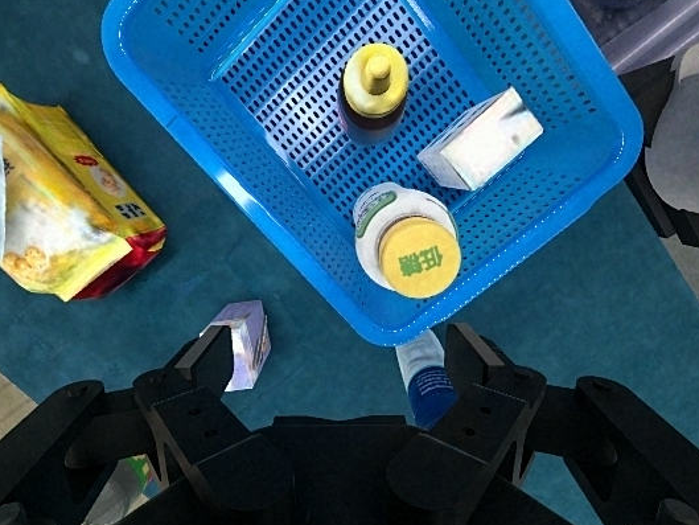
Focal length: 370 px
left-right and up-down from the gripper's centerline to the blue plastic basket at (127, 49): 0.155 m left, 0.158 m up
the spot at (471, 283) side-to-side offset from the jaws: 0.111 m right
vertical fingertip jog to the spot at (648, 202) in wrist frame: 0.042 m up
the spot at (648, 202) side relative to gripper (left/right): right
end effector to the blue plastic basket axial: 0.165 m
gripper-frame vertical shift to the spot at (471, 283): 0.019 m down
